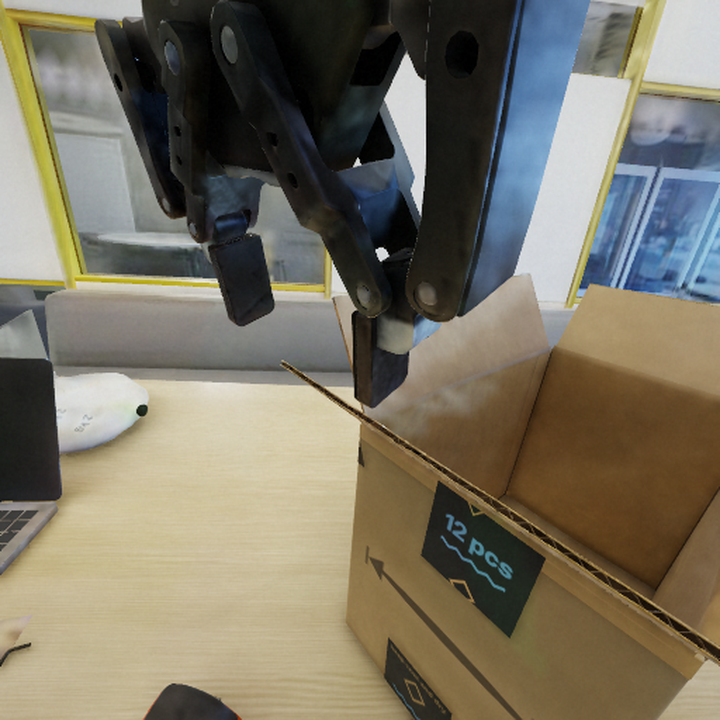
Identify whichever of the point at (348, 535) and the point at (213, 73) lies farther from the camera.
the point at (348, 535)
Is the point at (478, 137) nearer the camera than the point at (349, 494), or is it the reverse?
the point at (478, 137)
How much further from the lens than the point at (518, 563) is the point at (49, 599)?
19.2 cm
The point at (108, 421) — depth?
63.6 cm
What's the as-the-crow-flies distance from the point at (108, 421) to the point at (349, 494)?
46.3 cm
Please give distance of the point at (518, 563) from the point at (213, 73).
24.6 cm
